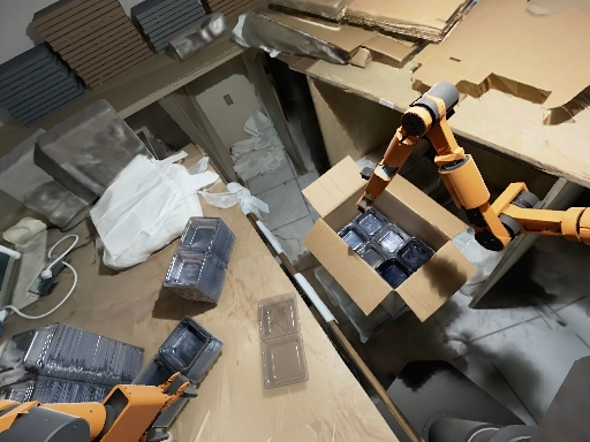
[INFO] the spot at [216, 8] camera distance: 1.89 meters
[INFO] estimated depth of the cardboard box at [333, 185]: 1.01 meters
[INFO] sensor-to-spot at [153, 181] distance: 1.06 meters
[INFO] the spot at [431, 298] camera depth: 0.80 meters
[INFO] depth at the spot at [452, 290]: 0.81 meters
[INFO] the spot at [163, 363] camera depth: 0.65 meters
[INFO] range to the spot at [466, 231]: 1.64 meters
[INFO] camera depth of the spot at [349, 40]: 1.11 meters
